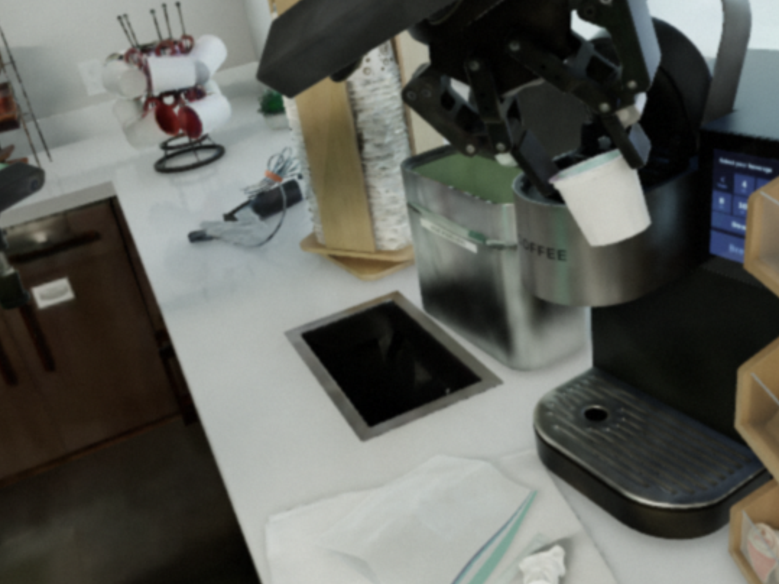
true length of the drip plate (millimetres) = 191
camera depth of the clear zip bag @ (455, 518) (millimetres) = 635
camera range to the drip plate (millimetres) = 723
